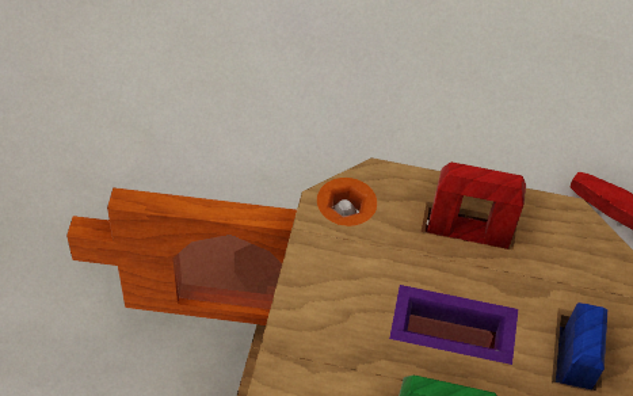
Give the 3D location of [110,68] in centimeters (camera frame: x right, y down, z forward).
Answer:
(-7.8, -4.9, 41.7)

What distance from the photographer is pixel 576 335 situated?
24.6cm

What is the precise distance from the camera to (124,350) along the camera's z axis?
34.5 cm

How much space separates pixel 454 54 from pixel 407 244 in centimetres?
18.0

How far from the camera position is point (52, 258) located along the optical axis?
36.4 centimetres

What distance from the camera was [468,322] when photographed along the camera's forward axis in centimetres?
26.0

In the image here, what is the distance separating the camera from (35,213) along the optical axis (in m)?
0.374

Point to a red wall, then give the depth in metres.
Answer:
(511, 208), 0.257 metres

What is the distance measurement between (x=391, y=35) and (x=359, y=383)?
0.720 ft

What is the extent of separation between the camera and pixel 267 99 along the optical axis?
412 mm

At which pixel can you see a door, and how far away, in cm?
(235, 273), 30.3 cm

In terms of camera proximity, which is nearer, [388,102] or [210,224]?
[210,224]

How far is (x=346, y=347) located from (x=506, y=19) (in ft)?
0.765

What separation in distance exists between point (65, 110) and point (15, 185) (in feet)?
0.122

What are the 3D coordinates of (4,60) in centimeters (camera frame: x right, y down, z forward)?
(-11.8, -5.2, 41.6)

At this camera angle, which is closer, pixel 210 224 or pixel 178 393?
pixel 210 224

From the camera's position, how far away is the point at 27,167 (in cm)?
38.6

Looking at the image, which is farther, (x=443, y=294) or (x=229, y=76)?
(x=229, y=76)

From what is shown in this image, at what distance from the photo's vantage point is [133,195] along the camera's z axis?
0.935ft
